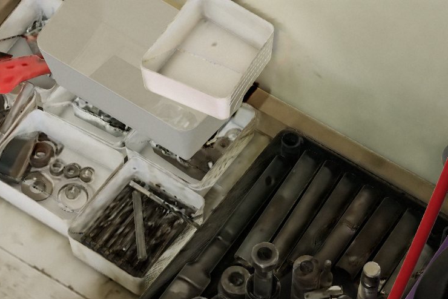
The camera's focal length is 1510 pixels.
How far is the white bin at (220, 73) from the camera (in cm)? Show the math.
Actual size ≈ 10.9 cm
Opposite edges: (175, 101), (242, 7)
Size in the image = √((242 − 175)² + (101 − 7)²) = 115 px
Depth = focal length × actual size / size in the image = 1510 × 10.9 / 115 = 143.1 cm
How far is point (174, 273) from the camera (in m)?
1.439
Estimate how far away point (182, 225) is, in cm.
145.4
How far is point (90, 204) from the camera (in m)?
1.461
